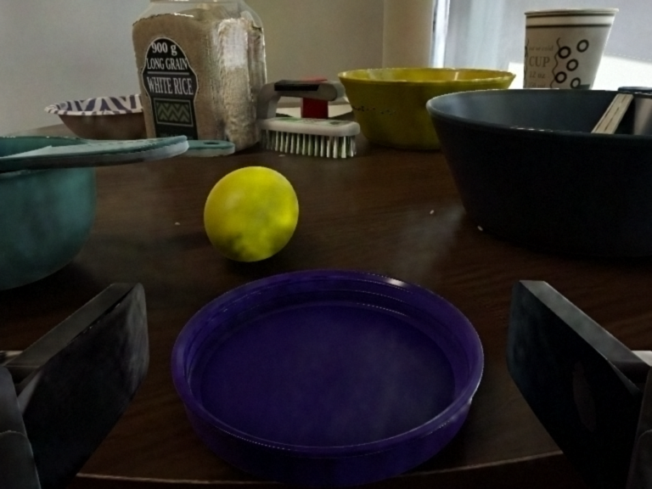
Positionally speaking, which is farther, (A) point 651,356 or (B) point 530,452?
(B) point 530,452

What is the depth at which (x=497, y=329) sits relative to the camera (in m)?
0.18

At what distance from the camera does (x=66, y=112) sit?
1.592ft

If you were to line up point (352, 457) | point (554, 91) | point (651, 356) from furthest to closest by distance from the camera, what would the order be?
1. point (554, 91)
2. point (352, 457)
3. point (651, 356)

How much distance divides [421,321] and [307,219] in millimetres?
130

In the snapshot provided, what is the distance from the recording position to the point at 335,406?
0.14 metres

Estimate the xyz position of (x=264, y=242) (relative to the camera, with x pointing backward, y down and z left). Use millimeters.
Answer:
(-217, -1, 28)

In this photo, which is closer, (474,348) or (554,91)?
(474,348)

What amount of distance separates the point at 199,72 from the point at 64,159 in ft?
0.91

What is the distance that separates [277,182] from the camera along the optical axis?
225 mm

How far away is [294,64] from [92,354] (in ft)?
6.45

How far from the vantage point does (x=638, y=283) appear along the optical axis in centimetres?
21.4

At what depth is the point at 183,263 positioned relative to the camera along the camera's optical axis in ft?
0.79

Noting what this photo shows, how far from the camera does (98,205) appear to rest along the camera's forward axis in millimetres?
324

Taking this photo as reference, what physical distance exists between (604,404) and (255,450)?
7.8cm

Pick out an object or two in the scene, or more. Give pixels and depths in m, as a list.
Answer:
- beige utensil (615,115): 0.304 m
- small teal measuring cup (24,162): 0.182 m
- purple jar lid (364,368): 0.158 m
- white printed paper cup (559,47): 0.485 m
- yellow lemon (244,222): 0.210 m
- scrub brush (295,137): 0.462 m

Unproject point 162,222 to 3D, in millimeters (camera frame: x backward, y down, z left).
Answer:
(-293, -13, 99)

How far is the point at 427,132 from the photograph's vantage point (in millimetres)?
446
